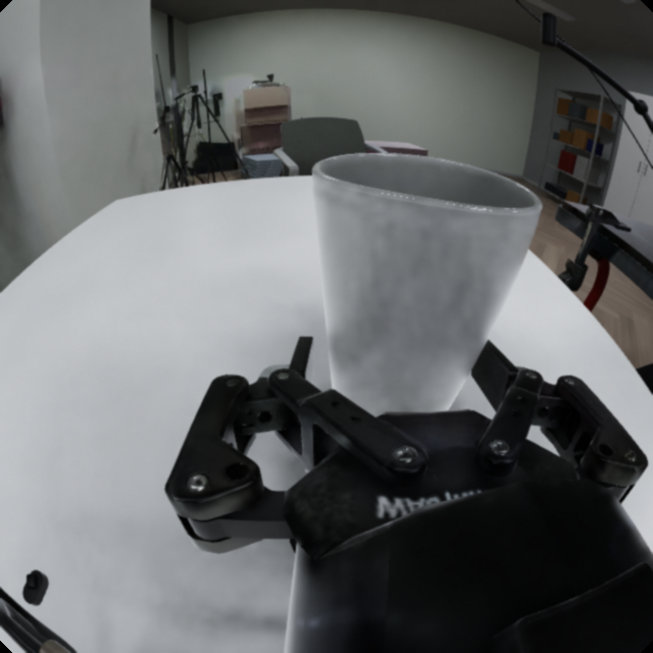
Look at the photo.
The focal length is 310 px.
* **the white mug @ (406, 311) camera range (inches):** 3.7
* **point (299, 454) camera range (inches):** 4.1
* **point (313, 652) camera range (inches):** 1.0
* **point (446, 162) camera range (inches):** 5.0
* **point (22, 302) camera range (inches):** 10.8
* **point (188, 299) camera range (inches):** 10.4
